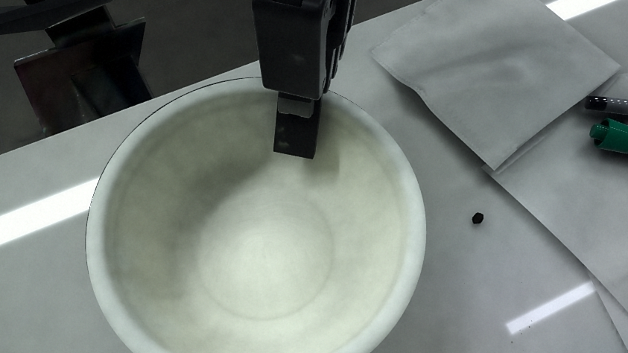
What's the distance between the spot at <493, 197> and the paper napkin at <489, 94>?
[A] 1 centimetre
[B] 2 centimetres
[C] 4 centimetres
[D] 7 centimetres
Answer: [D] 7 centimetres
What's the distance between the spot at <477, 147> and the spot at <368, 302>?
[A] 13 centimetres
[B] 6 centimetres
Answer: [A] 13 centimetres
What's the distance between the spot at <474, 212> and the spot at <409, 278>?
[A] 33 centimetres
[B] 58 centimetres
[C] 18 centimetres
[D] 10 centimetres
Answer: [D] 10 centimetres
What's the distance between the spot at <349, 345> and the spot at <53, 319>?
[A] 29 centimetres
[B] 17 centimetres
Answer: [B] 17 centimetres
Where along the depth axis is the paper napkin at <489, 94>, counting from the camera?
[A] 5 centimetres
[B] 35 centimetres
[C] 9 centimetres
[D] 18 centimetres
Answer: [B] 35 centimetres
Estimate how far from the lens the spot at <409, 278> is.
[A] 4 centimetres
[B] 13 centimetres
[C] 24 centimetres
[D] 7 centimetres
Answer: [C] 24 centimetres
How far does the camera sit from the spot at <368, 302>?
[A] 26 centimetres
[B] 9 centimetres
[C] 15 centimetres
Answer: [A] 26 centimetres
